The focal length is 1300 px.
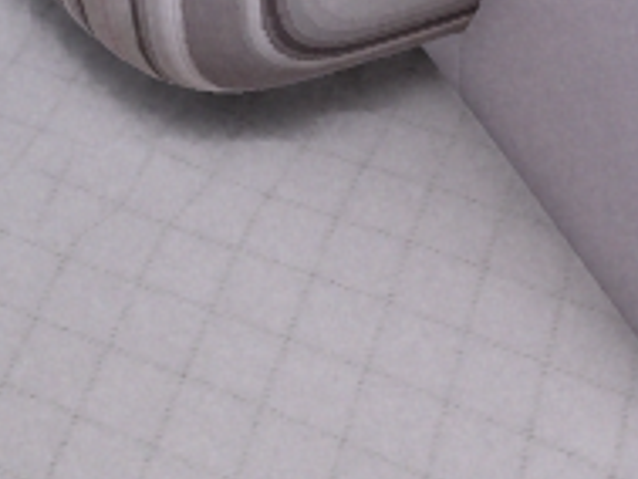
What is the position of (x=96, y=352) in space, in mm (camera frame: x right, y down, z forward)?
(-94, 48, 547)

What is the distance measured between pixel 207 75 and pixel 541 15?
0.476 ft

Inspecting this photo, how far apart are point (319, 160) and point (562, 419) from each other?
17.0cm

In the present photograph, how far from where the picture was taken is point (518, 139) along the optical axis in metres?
0.587

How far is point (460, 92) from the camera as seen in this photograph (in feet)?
2.082

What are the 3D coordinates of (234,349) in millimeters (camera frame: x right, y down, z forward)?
(-36, 46, 547)

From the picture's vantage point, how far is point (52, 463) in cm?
51.5

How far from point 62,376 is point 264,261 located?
0.102 m

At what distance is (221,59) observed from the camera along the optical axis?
1.777 ft

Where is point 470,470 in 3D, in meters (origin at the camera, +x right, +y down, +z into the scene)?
(0.060, 0.092, 0.516)

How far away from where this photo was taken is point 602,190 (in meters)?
0.522

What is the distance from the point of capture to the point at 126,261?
1.889 ft

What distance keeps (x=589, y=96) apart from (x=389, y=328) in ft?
0.429

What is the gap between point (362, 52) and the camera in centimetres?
56.0

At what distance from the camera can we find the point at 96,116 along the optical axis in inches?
24.90

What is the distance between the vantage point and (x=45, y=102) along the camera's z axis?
25.14 inches
